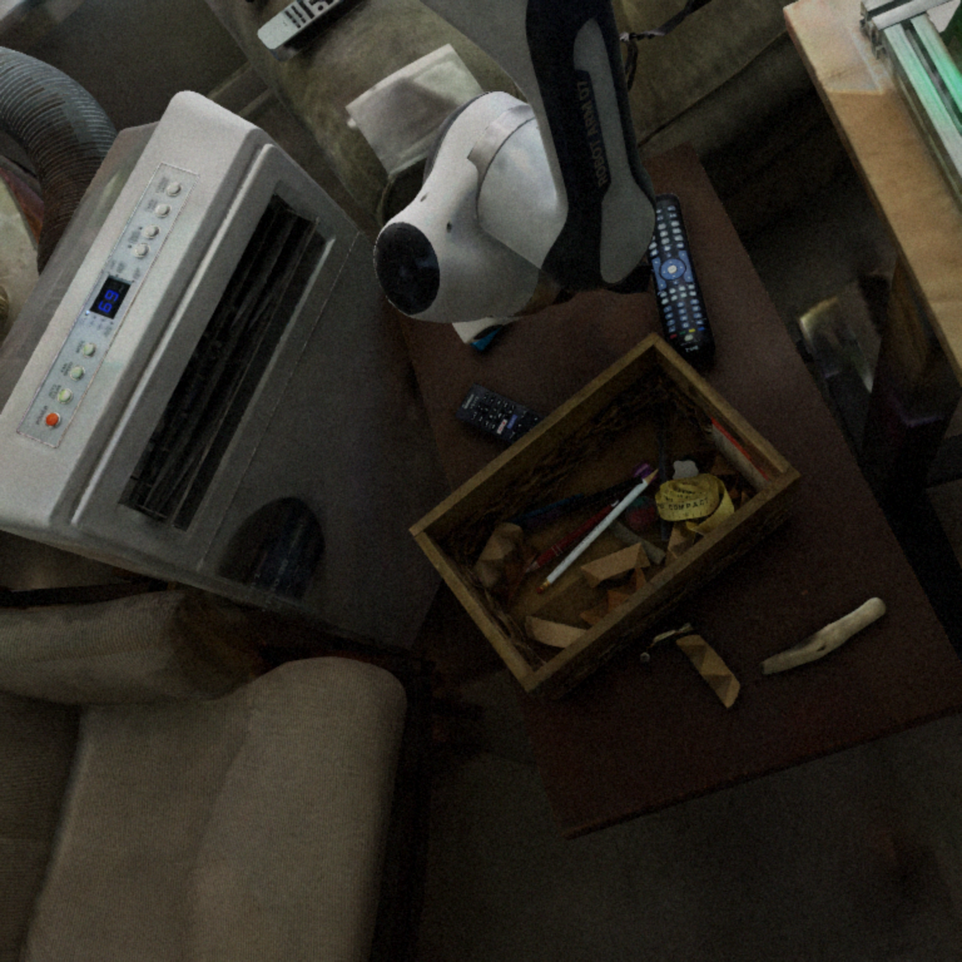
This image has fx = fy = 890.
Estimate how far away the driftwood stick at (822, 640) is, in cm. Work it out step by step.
Real span ≈ 12.2 cm
Opposite edges: (767, 673), (885, 605)
Apparent span = √((885 − 767)² + (673 − 605)²) = 136 px
Distance from the camera = focal length × real span / apparent span = 890 × 12.2 / 136 = 79.8 cm
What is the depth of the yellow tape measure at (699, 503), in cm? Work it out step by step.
Real span ≈ 6.8 cm
Opposite edges: (660, 515), (728, 496)
Apparent span = √((728 − 660)² + (515 − 496)²) = 71 px
Distance from the camera = focal length × real span / apparent span = 890 × 6.8 / 71 = 85.2 cm
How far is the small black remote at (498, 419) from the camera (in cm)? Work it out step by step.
Real span ≈ 4.6 cm
Opposite edges: (491, 435), (509, 398)
Apparent span = √((509 − 491)² + (435 − 398)²) = 41 px
Distance from the camera = focal length × real span / apparent span = 890 × 4.6 / 41 = 99.9 cm
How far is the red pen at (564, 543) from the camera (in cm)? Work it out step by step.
Real span ≈ 11.8 cm
Opposite edges: (526, 572), (619, 503)
Apparent span = √((619 − 526)² + (572 − 503)²) = 116 px
Distance from the camera = focal length × real span / apparent span = 890 × 11.8 / 116 = 90.5 cm
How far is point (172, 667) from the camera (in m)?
1.020
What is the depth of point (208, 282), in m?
0.896
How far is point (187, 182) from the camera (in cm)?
90.8
